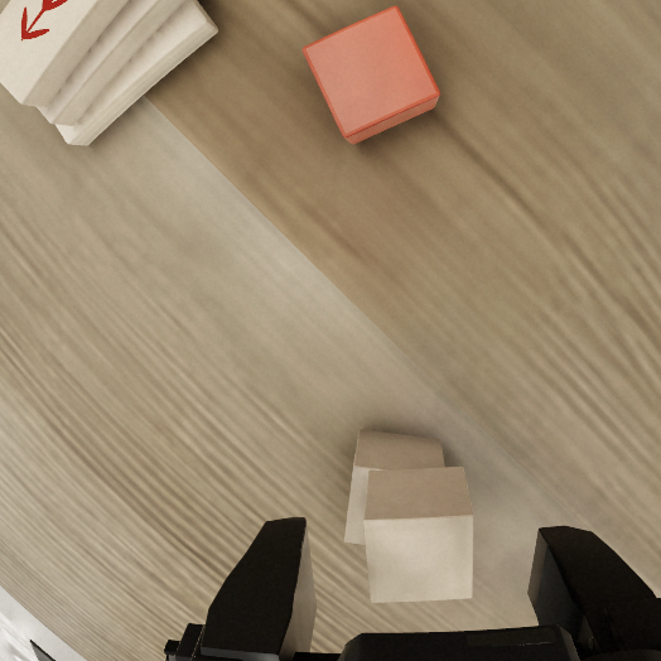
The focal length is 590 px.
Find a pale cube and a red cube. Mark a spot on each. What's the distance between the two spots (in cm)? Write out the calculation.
Pale cube: pixel (415, 558), depth ≈ 14.7 cm
Red cube: pixel (355, 75), depth ≈ 15.1 cm
Gap in the image plane ≈ 13.0 cm
Depth gap = 15.1 − 14.7 = 0.4 cm
Total distance = √(gap in the image plane² + depth gap²) = √(13.0² + 0.4²) = 13.0 cm
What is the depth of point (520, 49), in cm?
17.5
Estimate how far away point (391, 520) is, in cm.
14.5
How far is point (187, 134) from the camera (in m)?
0.181
